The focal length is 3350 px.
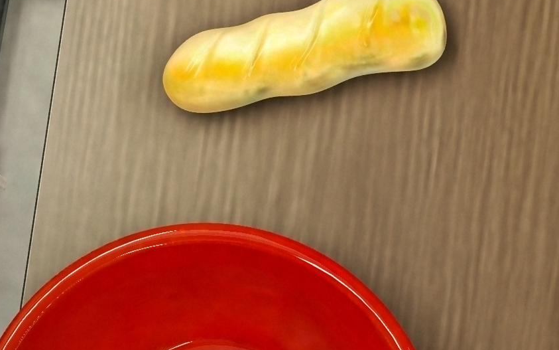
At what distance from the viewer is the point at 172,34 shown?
119.1 cm

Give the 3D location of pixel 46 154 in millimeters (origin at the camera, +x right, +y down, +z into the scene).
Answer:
(-83, -7, 1188)

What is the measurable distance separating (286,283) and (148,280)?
4.7 cm

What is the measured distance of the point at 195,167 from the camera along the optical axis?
1.184 metres

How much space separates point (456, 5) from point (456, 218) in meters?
0.076

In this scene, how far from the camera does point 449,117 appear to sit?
1.182m

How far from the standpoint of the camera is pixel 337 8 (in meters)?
1.162

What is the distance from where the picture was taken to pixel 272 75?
3.821 feet

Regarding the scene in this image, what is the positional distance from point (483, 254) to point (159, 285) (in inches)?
4.56

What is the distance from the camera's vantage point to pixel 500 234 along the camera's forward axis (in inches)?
46.26

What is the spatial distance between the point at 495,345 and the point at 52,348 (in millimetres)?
155

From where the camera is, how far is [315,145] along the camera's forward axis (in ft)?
3.881

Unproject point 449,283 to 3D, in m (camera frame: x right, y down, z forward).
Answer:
(0.059, 0.038, 1.174)

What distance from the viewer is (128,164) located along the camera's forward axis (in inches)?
46.68

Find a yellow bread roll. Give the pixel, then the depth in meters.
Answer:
(231,58), 1.162 meters
